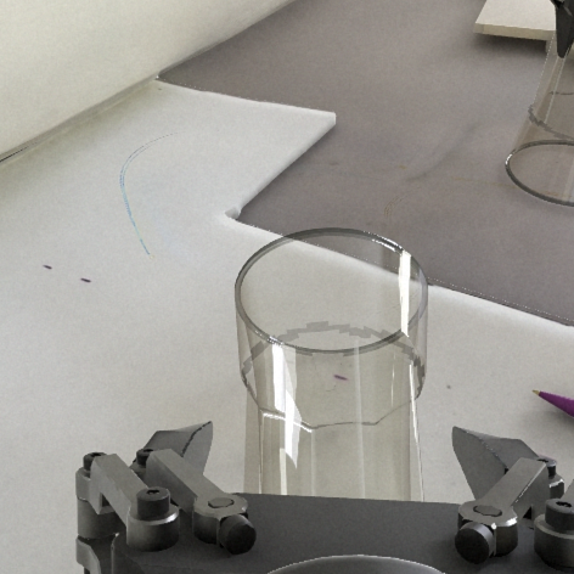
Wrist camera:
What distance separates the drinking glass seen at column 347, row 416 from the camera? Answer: 21 cm
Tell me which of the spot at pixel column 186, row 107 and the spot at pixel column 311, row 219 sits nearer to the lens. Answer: the spot at pixel column 311, row 219
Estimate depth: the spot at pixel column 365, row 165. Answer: 48 cm
